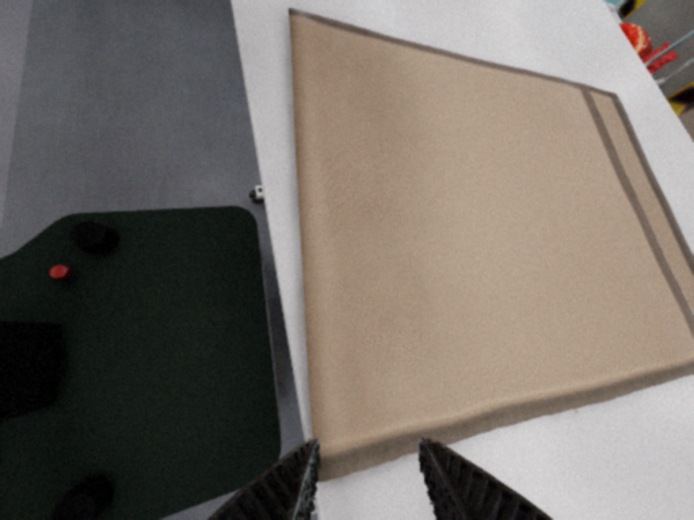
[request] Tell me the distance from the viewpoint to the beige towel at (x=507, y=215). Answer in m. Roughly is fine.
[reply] 0.21 m.
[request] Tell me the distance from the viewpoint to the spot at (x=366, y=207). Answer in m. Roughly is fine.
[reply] 0.17 m.
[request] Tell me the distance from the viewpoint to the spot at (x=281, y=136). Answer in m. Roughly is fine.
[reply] 0.18 m.
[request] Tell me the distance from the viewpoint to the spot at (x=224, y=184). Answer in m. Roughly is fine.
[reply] 0.96 m.
